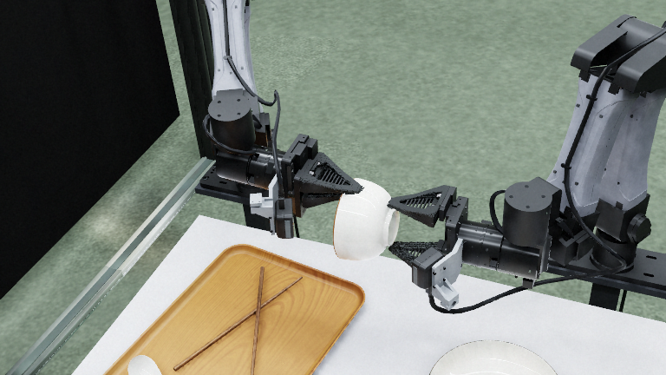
Prompt: Compute the depth of the white ceramic bowl at pixel x=353, y=227 in camera coordinates. Tell me briefly.
Response: Approximately 108cm.

Prompt: quick q: point x=108, y=155 farther from cam than the brown wooden chopstick at pixel x=199, y=351?
Response: Yep.

Prompt: What's the straight distance from the white ceramic bowl at pixel x=353, y=227 over to the brown wooden chopstick at pixel x=199, y=351? Answer in a sentence.
Response: I get 30cm.

Prompt: Which is more close to camera, point x=229, y=273 or point x=452, y=154? Answer in a sentence.
Response: Point x=229, y=273 is in front.

